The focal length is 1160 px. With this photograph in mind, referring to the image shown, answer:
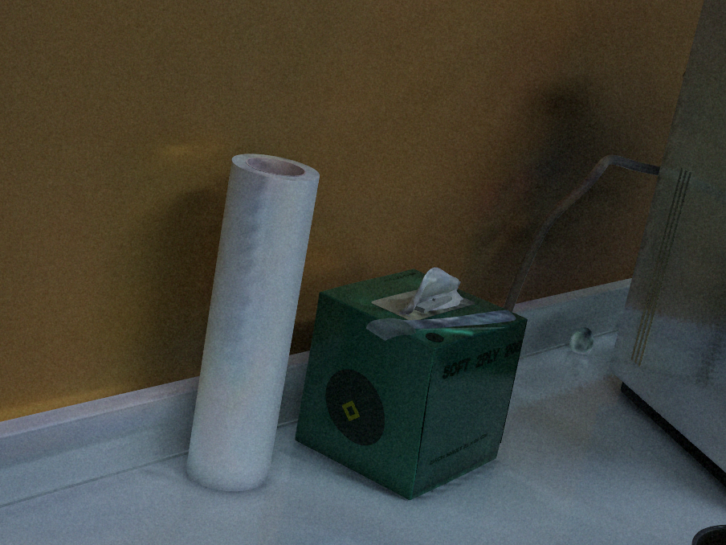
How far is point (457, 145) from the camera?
0.969 metres

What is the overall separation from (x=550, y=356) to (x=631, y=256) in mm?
209

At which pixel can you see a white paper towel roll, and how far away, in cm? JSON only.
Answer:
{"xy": [242, 322], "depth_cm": 73.1}

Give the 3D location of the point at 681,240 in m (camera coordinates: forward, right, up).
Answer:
(0.976, 0.268, 0.027)

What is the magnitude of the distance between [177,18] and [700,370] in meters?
0.503

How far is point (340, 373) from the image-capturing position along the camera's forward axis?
2.685 ft

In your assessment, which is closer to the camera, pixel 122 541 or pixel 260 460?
pixel 122 541

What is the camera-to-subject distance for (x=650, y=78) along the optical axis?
117.5cm

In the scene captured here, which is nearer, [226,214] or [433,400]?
[226,214]

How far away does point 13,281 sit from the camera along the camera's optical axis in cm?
68.6

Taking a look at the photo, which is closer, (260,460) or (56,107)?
(56,107)

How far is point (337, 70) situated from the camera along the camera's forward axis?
832 millimetres

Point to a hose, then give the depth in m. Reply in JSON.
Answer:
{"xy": [528, 257], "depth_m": 1.000}

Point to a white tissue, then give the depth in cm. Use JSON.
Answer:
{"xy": [428, 297], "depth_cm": 82.0}

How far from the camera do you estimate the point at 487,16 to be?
941 millimetres

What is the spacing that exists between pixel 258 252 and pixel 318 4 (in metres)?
0.191

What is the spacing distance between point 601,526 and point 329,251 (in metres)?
0.285

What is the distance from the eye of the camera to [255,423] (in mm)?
756

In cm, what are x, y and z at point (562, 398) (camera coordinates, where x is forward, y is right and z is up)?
(103.2, 17.8, -11.2)

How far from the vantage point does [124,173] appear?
2.364ft

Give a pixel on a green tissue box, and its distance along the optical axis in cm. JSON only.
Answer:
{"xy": [409, 437], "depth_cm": 78.9}
